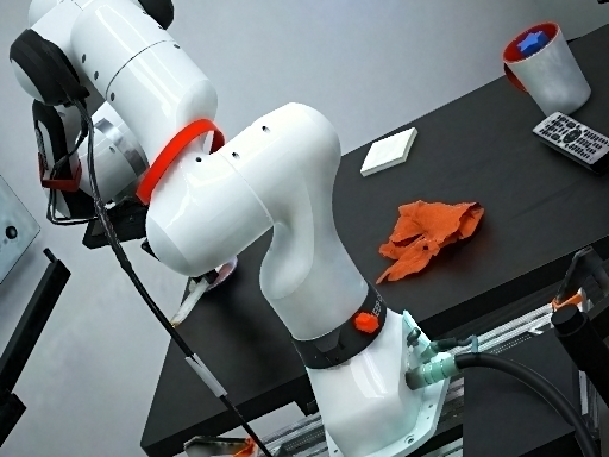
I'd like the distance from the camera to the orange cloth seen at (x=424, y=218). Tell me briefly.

About 10.2 ft from the camera.

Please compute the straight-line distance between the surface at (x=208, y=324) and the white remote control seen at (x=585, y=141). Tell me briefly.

2.1 ft

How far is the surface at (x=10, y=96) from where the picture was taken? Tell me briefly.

12.6 ft.

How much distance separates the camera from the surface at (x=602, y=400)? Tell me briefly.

I'd estimate 8.4 ft.

